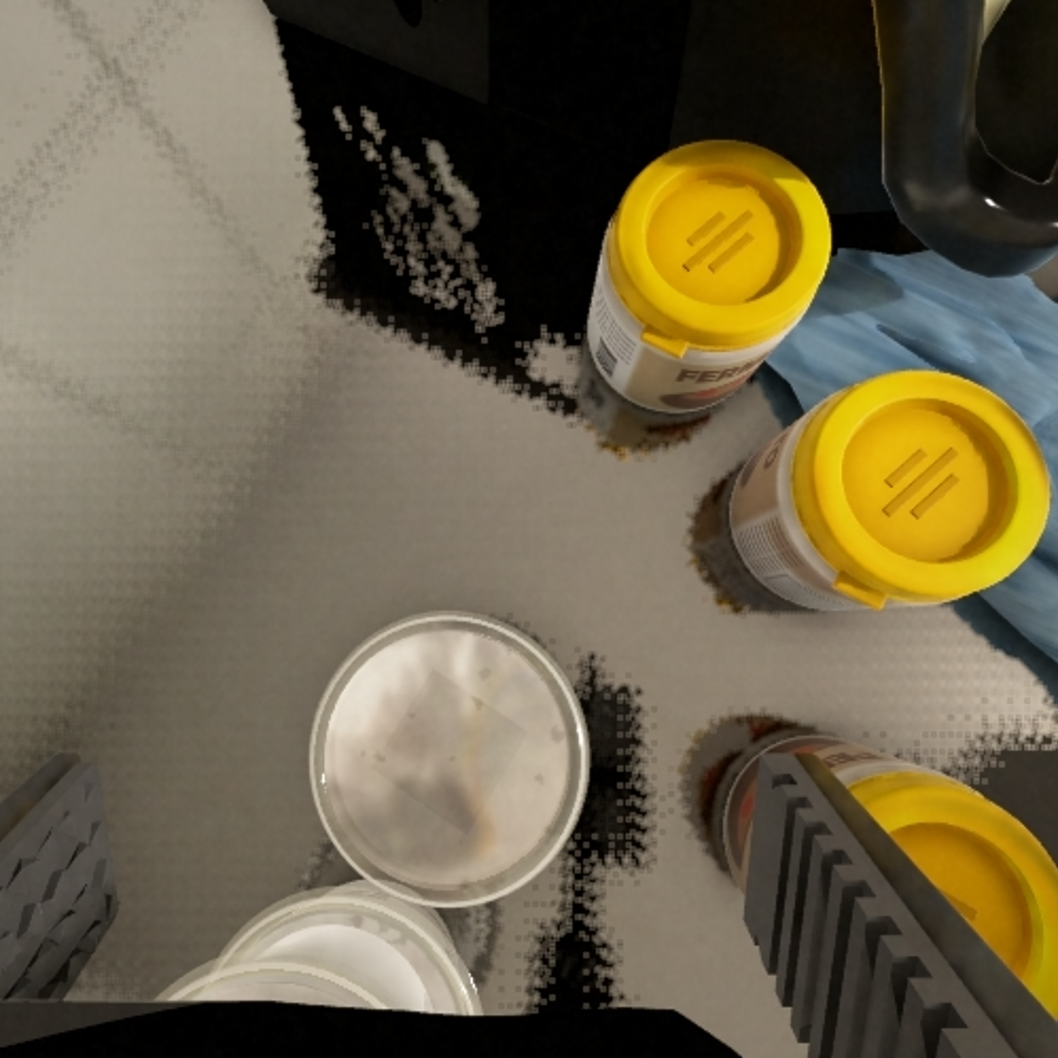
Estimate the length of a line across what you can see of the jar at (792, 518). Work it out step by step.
Actual size ≈ 5.2 cm
Endpoints: (779, 435), (806, 606)
Apparent size = √((806 - 779)² + (606 - 435)²) = 173 px
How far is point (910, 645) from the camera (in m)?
0.208
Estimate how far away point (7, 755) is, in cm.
21.8
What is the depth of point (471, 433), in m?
0.229
